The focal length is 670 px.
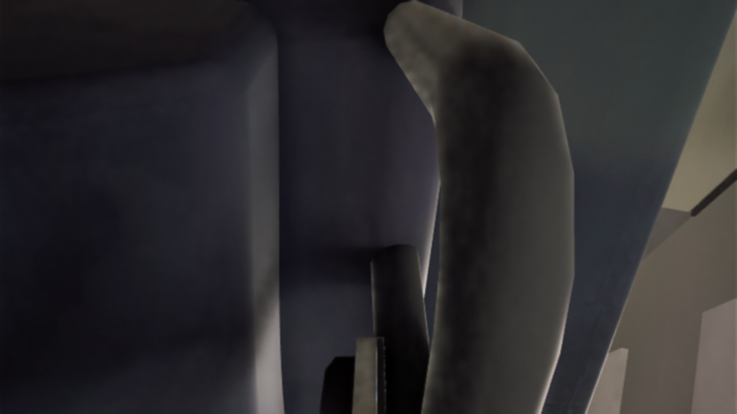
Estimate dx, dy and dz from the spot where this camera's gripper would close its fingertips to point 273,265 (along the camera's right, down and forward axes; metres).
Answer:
(-0.037, -0.023, 0.027)

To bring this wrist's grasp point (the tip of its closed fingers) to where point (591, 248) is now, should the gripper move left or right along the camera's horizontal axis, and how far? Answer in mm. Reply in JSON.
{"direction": "right", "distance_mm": 66}

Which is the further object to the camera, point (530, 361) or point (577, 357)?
point (577, 357)

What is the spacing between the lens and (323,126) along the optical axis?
0.566 feet

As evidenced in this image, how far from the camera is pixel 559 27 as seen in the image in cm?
18.6

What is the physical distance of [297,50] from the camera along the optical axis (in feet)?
0.529

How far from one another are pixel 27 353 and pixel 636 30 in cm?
17.3

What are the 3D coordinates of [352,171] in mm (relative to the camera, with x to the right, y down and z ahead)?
(-4, -10, 177)

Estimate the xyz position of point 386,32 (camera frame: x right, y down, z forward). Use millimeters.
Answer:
(4, -39, 149)

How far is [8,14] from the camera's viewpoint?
0.474 ft

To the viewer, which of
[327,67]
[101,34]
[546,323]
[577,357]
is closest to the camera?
[546,323]

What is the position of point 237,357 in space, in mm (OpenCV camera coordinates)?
(-34, 40, 176)

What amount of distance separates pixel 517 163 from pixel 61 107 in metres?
0.091

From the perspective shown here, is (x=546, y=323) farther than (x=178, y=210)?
No

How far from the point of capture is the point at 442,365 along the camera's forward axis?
0.236 ft

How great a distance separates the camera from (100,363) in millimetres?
158

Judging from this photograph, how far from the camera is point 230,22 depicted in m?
0.148

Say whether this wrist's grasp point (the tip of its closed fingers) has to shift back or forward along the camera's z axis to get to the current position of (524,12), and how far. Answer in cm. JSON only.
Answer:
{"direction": "forward", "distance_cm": 2.1}

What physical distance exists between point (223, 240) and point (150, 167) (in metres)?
0.026

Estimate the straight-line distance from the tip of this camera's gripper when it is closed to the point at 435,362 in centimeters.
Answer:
9.3

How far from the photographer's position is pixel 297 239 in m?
0.193

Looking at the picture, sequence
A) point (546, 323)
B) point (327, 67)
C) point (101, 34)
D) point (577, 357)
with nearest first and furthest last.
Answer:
point (546, 323), point (101, 34), point (327, 67), point (577, 357)

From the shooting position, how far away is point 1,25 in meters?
0.140

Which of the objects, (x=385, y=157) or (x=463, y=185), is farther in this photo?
(x=385, y=157)

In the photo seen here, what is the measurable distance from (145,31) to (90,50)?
13 millimetres
